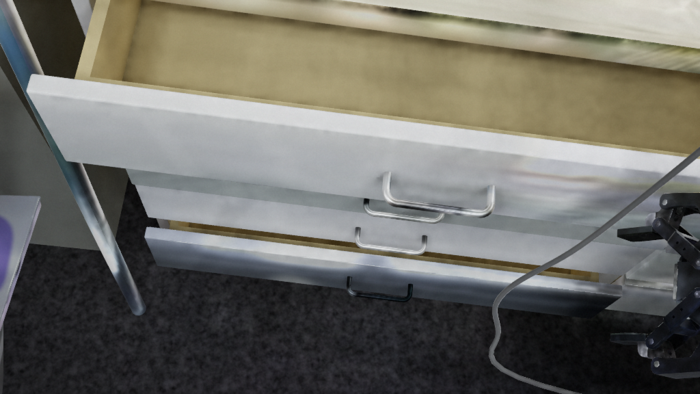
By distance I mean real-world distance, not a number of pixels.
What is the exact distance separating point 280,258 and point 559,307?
48.3cm

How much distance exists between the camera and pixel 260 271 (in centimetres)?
135.8

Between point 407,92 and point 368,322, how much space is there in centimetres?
71.6

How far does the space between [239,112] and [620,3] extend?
1.176ft

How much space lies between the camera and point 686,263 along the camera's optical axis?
653 mm

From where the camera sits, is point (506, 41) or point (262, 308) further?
point (262, 308)

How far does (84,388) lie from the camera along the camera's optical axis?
141.5 cm

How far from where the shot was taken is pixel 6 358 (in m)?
1.426

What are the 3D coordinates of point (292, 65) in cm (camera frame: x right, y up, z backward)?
(-6.1, 14.2, -87.1)

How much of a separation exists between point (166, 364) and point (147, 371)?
3.4 cm

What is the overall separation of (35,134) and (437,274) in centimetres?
62.8

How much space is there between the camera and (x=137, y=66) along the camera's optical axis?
85.6 centimetres

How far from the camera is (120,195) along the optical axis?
153.2 cm

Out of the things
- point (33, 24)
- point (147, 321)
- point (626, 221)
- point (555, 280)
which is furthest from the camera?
point (147, 321)

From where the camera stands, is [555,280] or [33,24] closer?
[33,24]

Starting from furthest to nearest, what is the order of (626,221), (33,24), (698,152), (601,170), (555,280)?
(555,280) → (33,24) → (626,221) → (601,170) → (698,152)

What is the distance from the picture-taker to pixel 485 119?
2.835 feet

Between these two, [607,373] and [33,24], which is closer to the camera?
[33,24]

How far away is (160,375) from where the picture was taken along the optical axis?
143.3 cm

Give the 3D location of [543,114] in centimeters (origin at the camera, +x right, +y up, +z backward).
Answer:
(20.8, 8.9, -87.2)

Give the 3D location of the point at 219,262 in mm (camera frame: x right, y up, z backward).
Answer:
(-215, -108, -1336)

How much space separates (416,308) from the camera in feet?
4.965

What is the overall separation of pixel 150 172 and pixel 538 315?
0.802 metres
